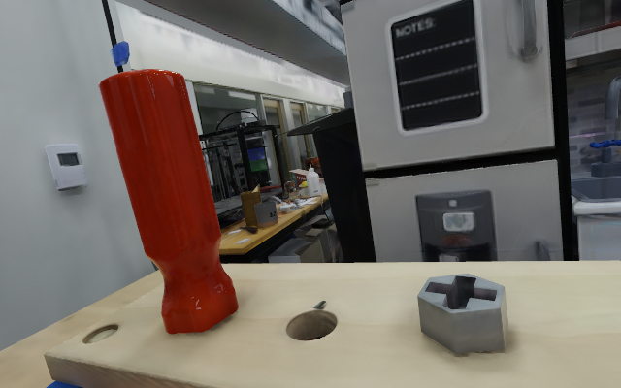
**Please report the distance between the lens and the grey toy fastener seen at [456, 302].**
About 8 centimeters.

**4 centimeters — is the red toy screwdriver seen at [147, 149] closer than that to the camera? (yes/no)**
No.

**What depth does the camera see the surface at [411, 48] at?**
About 48 centimeters.

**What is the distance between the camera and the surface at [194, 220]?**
About 9 centimeters.

